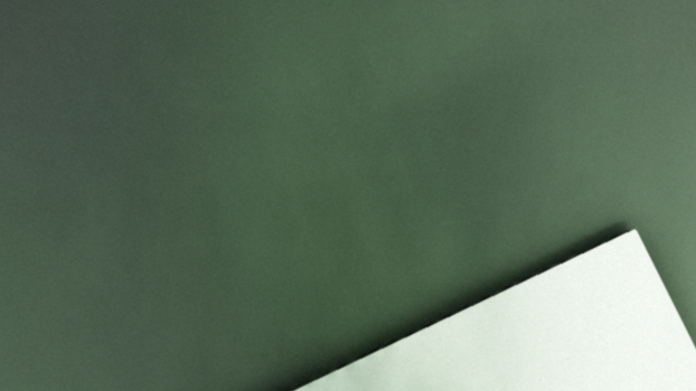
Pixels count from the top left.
Depth reading at the spot at pixel 130,295? A rough figure will do. -> 18 centimetres
What's the range from the camera to the spot at pixel 18,245? A rough figure will do. -> 19 centimetres
What depth would a depth sensor at the camera report for the spot at pixel 184,210? A rough figure will do. -> 18 centimetres
Give me the depth of the spot at pixel 499,254. A rough figure will do. -> 18 centimetres
Judge whether the spot at pixel 217,346 lies more than 10 centimetres away from the camera. Reply YES or NO. -> YES
Does the spot at pixel 363,275 lie beyond 30 centimetres of the camera? Reply YES or NO. -> NO
